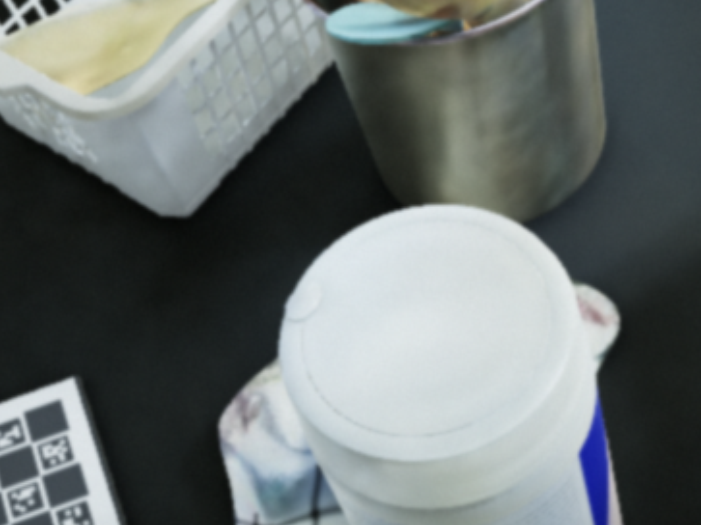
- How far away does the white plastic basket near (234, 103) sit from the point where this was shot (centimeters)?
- 85.3 centimetres
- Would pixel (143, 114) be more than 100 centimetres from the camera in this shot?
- nope
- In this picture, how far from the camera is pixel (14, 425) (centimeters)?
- 81.1 centimetres
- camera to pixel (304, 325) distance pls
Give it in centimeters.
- 55.9 centimetres
